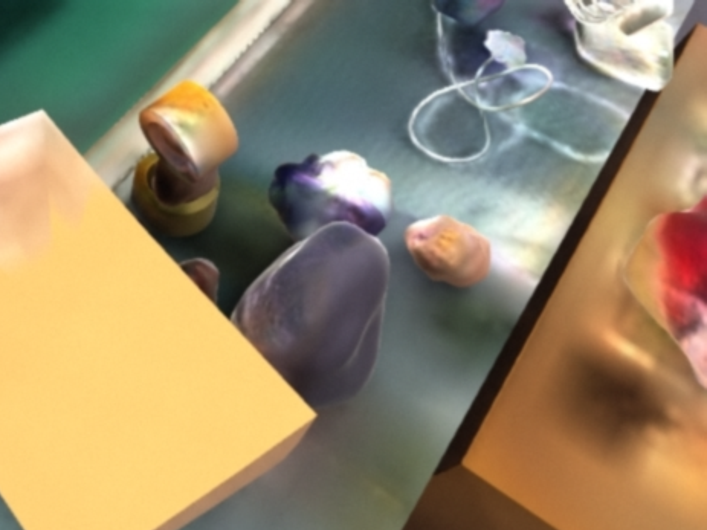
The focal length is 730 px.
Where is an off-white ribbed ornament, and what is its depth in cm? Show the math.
Pixel: (646, 49)
Opposite edges: (572, 45), (673, 45)
Size in the image = 673 - 572 = 101 px
True size: about 12.7 cm
Distance from the camera = focal length * true size / size in the image = 730 * 12.7 / 101 = 91.8 cm
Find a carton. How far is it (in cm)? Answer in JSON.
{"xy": [122, 367], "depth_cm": 37.0}
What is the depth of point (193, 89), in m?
0.57
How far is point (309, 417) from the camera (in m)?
0.38
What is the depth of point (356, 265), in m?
0.54
